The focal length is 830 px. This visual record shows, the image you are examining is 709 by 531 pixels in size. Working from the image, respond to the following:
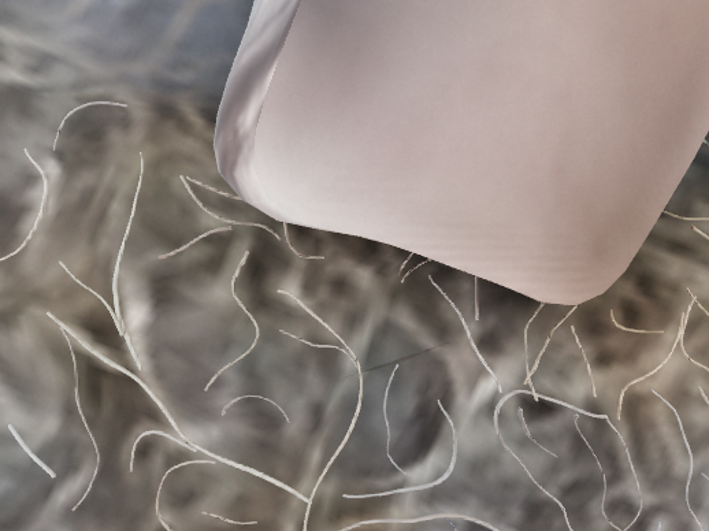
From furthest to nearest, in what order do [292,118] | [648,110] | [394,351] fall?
[394,351], [648,110], [292,118]

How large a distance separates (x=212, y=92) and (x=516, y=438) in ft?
0.447

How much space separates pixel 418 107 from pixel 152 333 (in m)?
0.096

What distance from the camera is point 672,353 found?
24.2cm

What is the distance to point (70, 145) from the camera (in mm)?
242

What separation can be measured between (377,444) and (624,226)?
0.300ft

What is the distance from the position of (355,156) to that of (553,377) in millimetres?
94

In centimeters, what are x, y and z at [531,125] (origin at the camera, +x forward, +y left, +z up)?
(20.3, -4.3, 3.4)

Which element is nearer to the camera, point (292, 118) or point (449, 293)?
point (292, 118)

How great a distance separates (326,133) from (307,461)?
0.096 meters

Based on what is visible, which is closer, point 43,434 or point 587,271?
point 587,271

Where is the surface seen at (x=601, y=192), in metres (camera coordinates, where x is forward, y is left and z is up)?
(0.207, -0.062, 0.018)

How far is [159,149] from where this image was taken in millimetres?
242

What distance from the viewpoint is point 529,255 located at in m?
0.200

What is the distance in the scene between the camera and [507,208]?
0.200 metres

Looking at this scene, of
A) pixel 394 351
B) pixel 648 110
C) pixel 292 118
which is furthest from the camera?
pixel 394 351

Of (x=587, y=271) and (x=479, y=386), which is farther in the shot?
(x=479, y=386)

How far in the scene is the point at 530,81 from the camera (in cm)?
20.4

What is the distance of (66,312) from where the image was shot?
23.0 centimetres

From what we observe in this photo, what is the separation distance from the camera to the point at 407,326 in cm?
23.4

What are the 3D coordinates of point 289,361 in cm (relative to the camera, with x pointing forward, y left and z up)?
(23.8, 1.9, -2.8)

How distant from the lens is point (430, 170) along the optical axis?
0.645 ft
